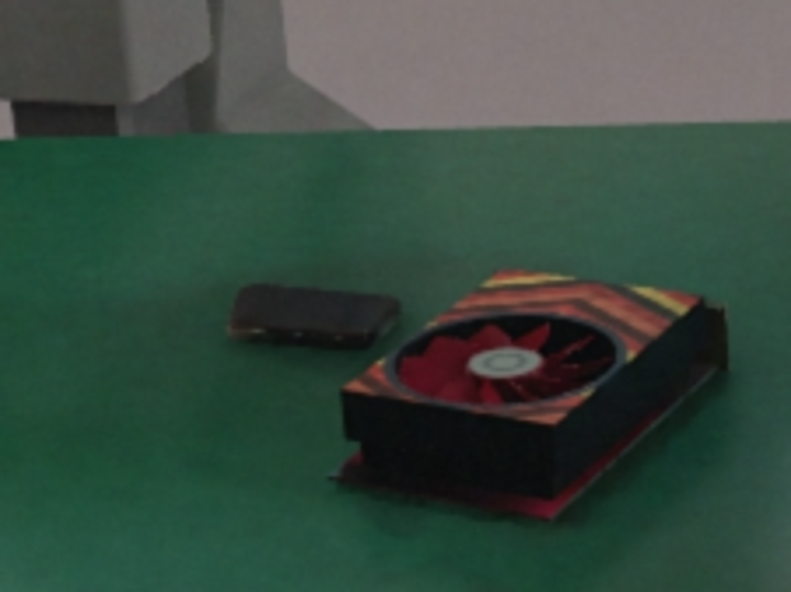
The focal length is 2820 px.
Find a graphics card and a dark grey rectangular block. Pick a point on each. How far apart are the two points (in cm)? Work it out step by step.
Graphics card: pixel (505, 394), depth ≈ 120.4 cm
Dark grey rectangular block: pixel (313, 310), depth ≈ 138.2 cm
Difference across the image ≈ 7.8 cm
Depth difference = 138.2 - 120.4 = 17.8 cm
Total distance = √(difference across the image² + depth difference²) = √(7.8² + 17.8²) = 19.4 cm
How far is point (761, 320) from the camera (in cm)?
133.3
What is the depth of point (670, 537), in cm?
113.4
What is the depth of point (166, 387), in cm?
133.6
